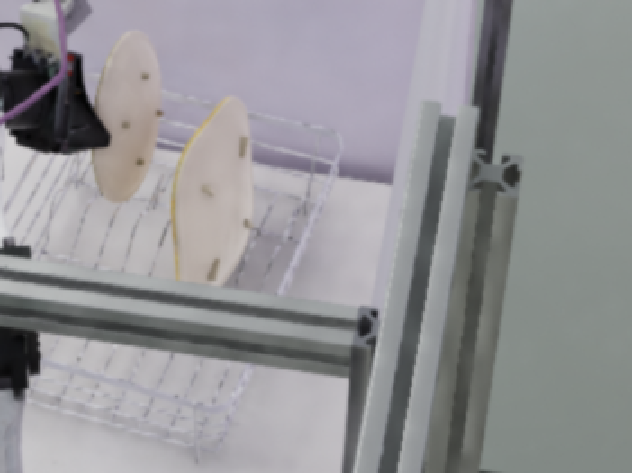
1. The round plate at (134, 83) — depth (cm)? Say it as you would aloud.
two hundred fifty-one centimetres
2. depth from camera for the white wire dish rack at (227, 421)
Give it in cm. Say it as you would aloud.
two hundred forty-four centimetres
3. Along the viewing direction, how far away is point (343, 81) (cm)? Say it as you would aloud.
two hundred sixty-nine centimetres
4. How far off is the white wire dish rack at (227, 421) from point (429, 207) (cm)? Say it as you would aloud.
one hundred twenty-five centimetres
5. Less than 200 centimetres between the lens and point (234, 112)? Write 1 for yes and 0 for no.
0
